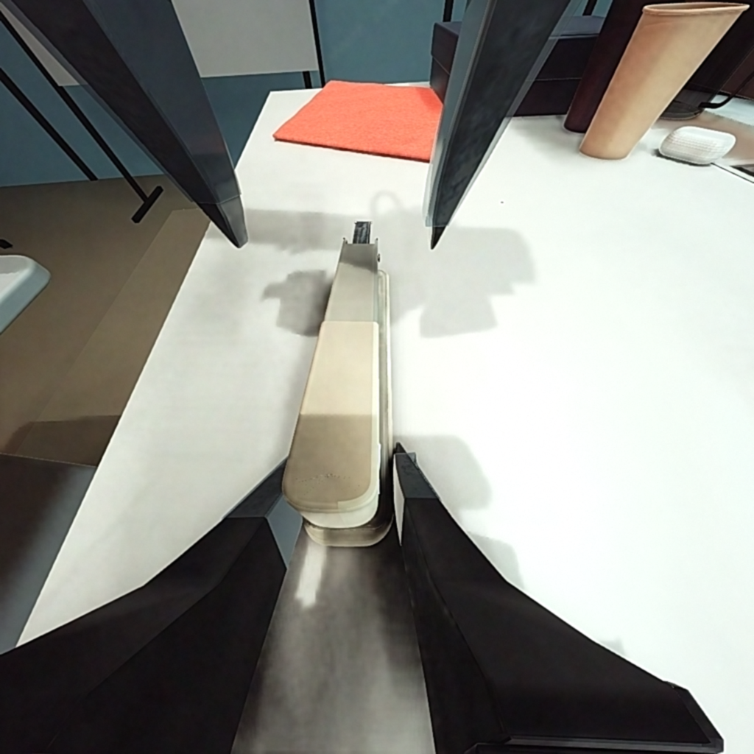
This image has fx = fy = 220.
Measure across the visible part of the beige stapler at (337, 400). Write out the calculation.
True span ≈ 12.6 cm
Endpoints: (337, 264), (337, 546)
Span in the image = 546 - 264 = 282 px
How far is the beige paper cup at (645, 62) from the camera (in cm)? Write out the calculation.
True span ≈ 6.7 cm
Endpoints: (626, 47), (679, 90)
Span in the image = √((679 - 626)² + (90 - 47)²) = 68 px
Distance = focal length · true span / span in the image = 220 · 6.7 / 68 = 21.7 cm
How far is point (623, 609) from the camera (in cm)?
8.0
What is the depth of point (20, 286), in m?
0.194
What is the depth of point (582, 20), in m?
0.368
